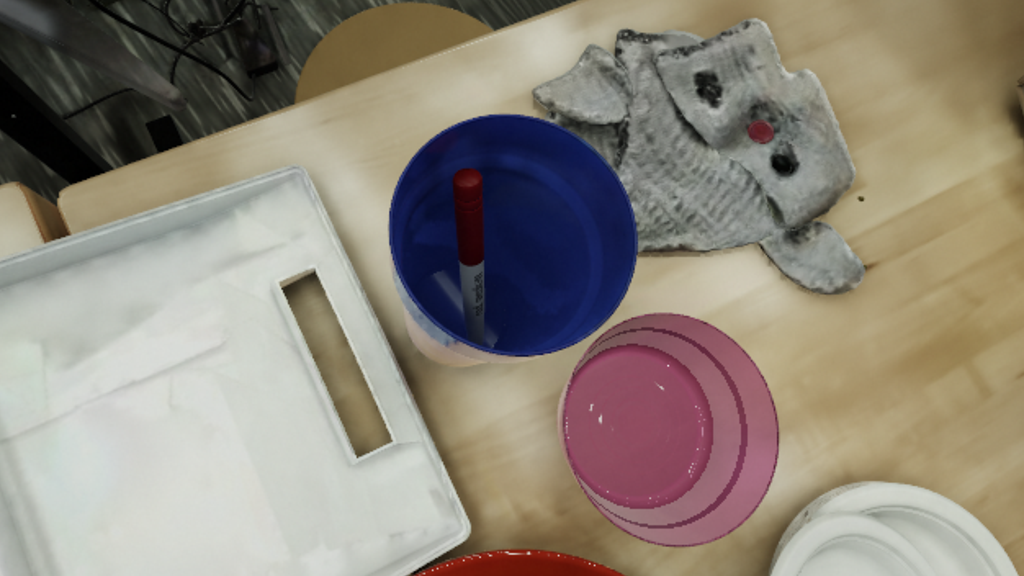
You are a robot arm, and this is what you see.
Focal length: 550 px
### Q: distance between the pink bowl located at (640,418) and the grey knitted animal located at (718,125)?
Approximately 8.1 in.

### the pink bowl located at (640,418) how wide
Approximately 4.6 in.

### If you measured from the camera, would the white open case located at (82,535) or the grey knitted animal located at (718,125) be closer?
The white open case.

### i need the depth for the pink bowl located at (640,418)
Approximately 13.0 in.

